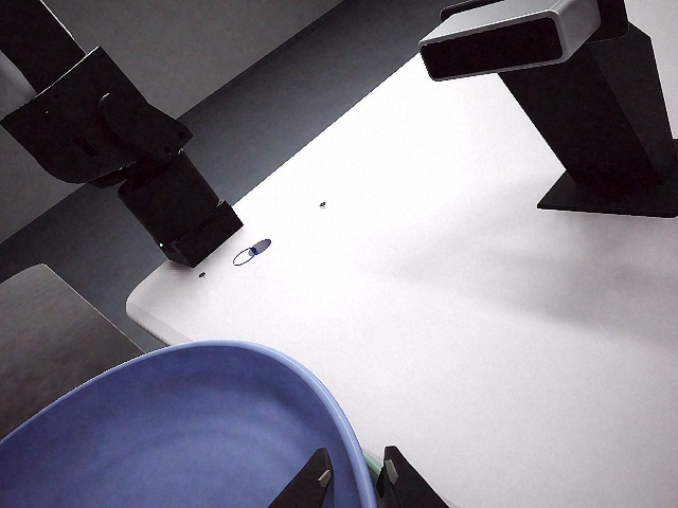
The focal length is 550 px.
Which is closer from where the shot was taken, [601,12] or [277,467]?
[277,467]

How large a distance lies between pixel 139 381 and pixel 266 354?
2.61 inches

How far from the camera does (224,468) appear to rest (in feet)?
0.546

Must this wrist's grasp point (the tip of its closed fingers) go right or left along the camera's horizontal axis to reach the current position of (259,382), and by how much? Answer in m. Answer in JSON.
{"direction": "left", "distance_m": 0.028}

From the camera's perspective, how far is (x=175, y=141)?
1.296 ft

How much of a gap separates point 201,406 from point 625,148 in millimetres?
202

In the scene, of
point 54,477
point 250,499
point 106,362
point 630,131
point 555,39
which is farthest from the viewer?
point 106,362

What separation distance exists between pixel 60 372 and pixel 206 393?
0.271 m

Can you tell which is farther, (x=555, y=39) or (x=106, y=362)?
(x=106, y=362)

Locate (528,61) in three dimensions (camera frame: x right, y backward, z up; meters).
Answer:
(0.063, -0.184, 0.064)

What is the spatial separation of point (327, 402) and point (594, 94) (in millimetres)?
167

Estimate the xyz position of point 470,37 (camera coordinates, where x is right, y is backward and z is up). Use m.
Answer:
(0.046, -0.193, 0.076)

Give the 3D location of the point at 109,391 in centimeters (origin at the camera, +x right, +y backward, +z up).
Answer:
(-8.2, -19.7, -4.9)

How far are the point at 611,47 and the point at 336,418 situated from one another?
174 millimetres

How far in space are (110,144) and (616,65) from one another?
0.973ft

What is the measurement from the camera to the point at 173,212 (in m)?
0.410

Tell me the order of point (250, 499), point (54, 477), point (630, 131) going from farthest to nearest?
point (630, 131) → point (54, 477) → point (250, 499)

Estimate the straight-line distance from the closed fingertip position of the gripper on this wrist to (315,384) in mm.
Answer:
23

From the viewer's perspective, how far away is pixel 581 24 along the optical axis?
175 millimetres

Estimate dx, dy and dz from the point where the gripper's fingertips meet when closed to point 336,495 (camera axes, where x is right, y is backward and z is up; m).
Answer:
(-0.004, -0.008, -0.008)

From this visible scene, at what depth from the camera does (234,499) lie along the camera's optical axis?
0.155 meters

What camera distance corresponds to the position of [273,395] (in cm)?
16.2

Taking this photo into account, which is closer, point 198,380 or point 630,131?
point 198,380

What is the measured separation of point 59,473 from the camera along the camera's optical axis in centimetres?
19.8

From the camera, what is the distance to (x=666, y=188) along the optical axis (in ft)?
0.804

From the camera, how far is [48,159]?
376 millimetres

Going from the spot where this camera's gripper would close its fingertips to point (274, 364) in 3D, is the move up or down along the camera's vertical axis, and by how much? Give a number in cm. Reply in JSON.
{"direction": "up", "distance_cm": 1.8}
